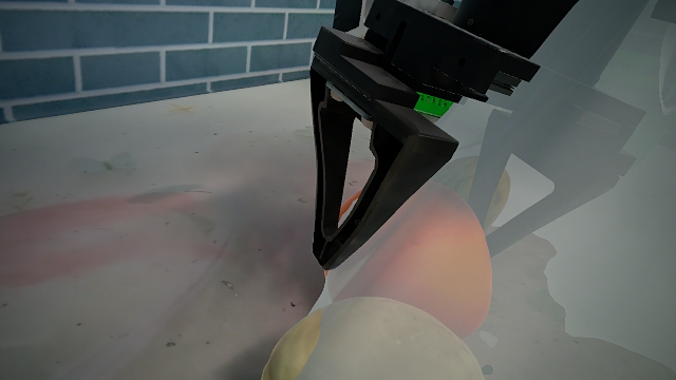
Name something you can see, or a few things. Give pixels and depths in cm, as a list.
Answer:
- pale yellow fruit (283, 364): 13.5 cm

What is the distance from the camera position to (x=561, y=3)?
0.475ft

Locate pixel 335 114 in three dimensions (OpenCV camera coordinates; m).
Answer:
(-0.001, -0.028, 0.176)

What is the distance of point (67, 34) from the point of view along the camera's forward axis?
1.408 feet

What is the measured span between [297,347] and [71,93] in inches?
16.67

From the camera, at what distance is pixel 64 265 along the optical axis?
242 mm

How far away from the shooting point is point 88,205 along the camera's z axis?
0.967 ft

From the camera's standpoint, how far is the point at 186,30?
1.714ft

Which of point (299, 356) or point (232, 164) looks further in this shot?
point (232, 164)

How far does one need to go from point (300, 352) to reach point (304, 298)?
11.2cm

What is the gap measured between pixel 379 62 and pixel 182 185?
214 mm

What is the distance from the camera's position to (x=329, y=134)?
0.18 meters

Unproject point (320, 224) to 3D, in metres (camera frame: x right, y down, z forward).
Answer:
(-0.007, 0.014, 0.191)

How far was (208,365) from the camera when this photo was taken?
19.8 cm

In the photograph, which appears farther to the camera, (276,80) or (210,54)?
(276,80)

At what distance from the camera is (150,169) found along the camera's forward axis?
1.150ft

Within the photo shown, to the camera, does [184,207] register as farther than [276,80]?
No

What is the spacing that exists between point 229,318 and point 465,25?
16.4 cm
